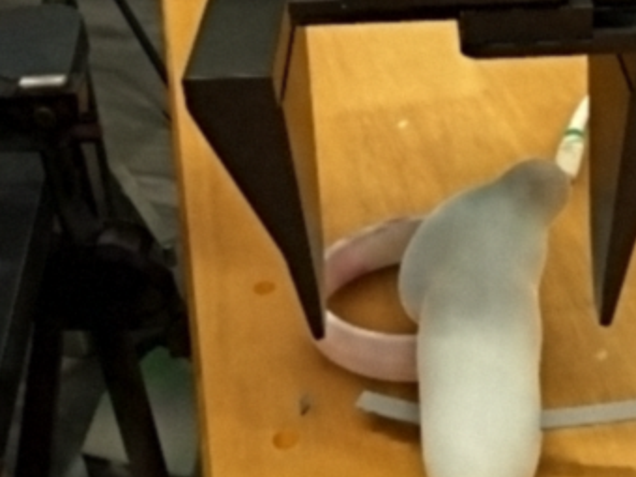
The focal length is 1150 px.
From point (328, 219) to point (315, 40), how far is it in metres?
0.167

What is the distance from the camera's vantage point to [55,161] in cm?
49.6

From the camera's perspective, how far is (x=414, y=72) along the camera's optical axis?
556 mm

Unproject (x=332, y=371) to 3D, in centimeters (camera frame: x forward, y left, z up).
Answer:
(38.0, -0.5, -4.4)

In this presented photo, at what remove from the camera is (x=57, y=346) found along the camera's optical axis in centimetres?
54.7

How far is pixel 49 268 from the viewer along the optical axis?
0.518 meters

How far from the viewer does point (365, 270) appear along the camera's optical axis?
0.422 metres

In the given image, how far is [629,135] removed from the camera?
0.266 m

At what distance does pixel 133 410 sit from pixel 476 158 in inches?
8.44

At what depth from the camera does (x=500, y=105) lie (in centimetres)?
52.1

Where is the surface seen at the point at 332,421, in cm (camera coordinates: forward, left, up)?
(36.0, -0.4, -5.7)

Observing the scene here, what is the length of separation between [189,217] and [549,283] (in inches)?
5.79

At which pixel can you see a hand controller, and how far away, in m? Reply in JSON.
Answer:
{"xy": [500, 260], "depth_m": 0.352}

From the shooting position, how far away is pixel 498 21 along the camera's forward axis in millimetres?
254

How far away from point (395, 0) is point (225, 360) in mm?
173
